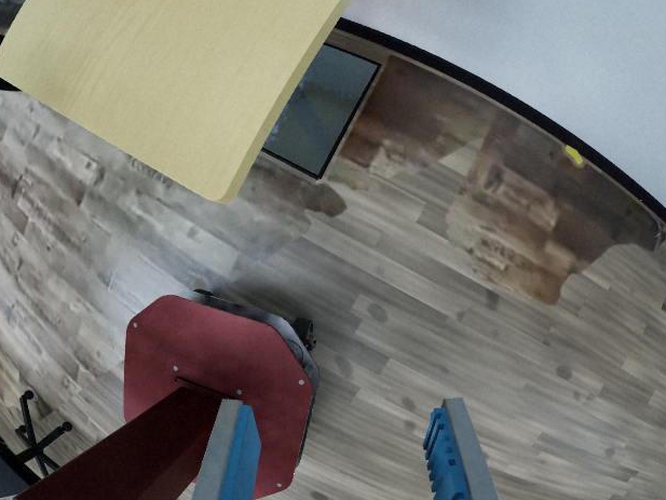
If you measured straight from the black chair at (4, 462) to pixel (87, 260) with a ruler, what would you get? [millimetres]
924
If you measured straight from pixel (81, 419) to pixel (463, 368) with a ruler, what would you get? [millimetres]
1621
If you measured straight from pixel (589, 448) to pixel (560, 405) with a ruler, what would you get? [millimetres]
277
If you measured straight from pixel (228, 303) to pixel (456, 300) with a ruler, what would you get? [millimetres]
643
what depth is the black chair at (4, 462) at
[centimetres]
78.3
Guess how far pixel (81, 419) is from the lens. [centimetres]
123.0
